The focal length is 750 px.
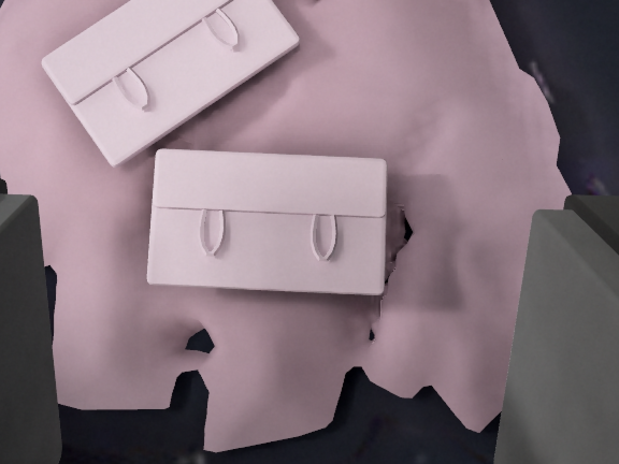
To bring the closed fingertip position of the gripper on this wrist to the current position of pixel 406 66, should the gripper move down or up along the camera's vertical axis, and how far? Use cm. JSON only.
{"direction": "up", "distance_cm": 3.5}

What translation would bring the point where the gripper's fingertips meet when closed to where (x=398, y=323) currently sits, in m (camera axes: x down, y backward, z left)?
(0.005, -0.051, -0.016)

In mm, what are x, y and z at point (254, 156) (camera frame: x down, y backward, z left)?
(-11, -109, 8)

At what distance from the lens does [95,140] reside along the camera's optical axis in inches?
4.29

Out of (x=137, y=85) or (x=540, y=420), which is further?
(x=137, y=85)

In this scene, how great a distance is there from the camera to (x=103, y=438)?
0.389 ft

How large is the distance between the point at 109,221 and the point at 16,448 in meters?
0.06

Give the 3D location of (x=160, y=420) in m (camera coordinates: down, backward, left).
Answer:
(0.030, -0.120, 0.024)

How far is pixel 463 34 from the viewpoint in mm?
124

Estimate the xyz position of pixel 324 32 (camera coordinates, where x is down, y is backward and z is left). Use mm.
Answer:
(-31, -117, -2)

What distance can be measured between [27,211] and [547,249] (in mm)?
41

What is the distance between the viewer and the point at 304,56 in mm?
117

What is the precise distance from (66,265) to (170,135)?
0.088ft

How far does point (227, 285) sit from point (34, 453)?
46 mm

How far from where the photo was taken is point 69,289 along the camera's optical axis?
0.389 feet

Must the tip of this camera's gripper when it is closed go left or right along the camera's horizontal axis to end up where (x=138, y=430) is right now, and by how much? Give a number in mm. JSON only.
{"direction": "left", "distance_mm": 25}

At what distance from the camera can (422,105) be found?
11.9cm

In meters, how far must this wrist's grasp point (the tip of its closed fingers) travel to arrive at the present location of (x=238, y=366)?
0.05

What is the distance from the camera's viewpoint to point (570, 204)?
0.06 meters

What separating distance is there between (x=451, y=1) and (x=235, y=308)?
0.200 feet

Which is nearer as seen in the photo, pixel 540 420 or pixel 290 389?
pixel 540 420

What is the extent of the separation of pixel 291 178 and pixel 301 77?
0.02 meters

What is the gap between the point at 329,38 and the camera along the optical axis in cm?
11.7

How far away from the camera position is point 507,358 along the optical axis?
0.12 meters
